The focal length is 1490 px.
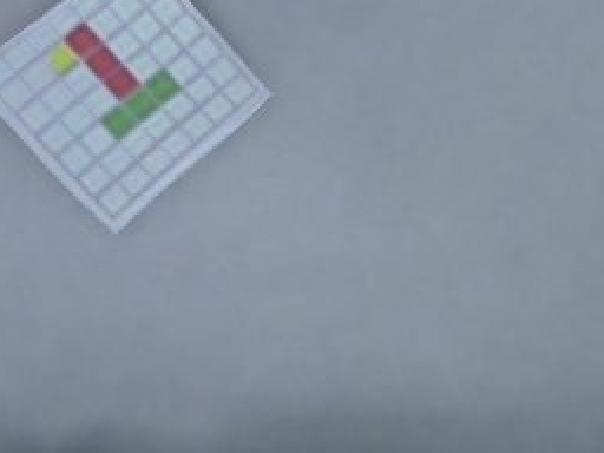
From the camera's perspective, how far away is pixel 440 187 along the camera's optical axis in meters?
0.465

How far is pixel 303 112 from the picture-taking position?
46.5 cm

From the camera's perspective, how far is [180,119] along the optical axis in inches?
18.12

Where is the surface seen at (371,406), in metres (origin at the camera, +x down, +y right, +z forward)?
(0.055, 0.021, 0.453)

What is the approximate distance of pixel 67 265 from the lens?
45.2 centimetres

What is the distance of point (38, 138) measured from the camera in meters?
0.455

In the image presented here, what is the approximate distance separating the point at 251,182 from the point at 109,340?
65 mm

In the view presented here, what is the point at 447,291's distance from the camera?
1.511 ft

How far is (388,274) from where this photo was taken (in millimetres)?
460

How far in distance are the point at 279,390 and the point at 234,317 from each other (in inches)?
1.03

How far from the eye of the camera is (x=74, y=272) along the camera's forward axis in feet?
1.482

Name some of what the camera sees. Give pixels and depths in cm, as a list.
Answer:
- pattern card (109,128): 45.8 cm

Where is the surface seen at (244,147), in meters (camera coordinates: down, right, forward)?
(-0.025, -0.018, 0.462)

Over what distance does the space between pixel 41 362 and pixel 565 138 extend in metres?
0.177

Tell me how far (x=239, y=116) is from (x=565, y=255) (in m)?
0.111
